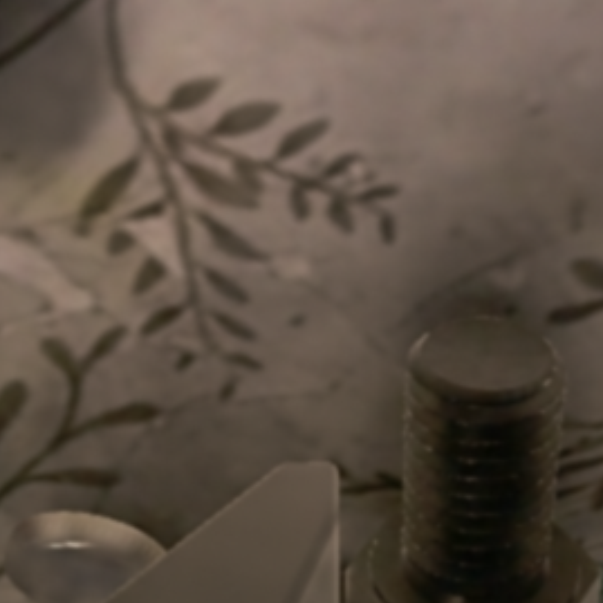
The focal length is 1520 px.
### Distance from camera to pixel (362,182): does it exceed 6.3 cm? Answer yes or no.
yes

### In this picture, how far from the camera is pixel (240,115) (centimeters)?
Roughly 12.6 cm.

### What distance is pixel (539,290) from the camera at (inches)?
Roughly 5.4 in from the viewpoint.

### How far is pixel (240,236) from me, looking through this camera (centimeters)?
Around 13.4 cm.

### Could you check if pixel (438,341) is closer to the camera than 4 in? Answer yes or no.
no

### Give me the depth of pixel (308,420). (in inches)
I'd estimate 5.9 in.

